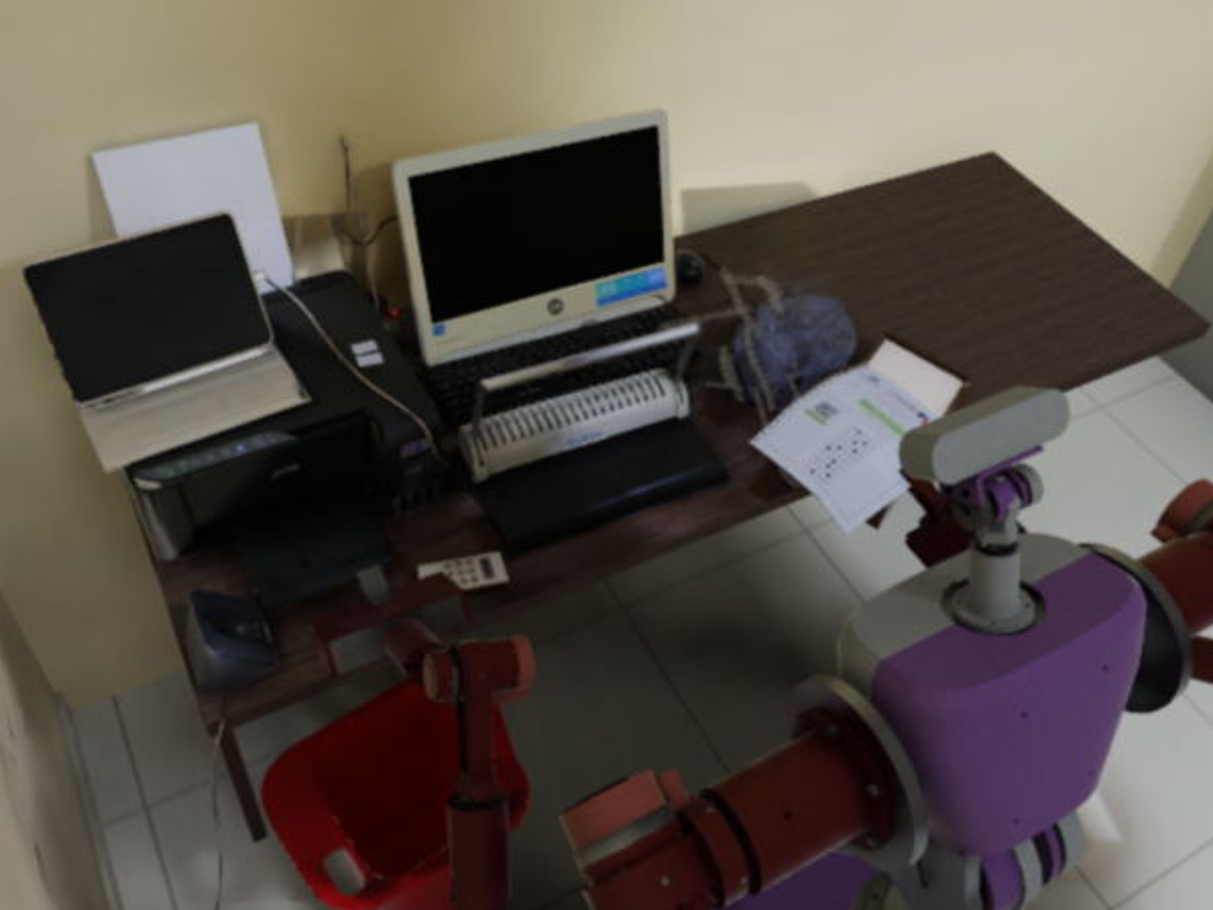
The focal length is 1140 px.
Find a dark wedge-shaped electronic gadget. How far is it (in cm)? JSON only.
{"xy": [218, 660], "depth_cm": 133.4}
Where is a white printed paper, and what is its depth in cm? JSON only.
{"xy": [841, 434], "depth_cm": 161.3}
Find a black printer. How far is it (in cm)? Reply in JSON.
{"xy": [347, 448], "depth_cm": 150.4}
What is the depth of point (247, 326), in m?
1.505
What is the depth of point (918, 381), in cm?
183.5
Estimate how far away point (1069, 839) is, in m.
1.128
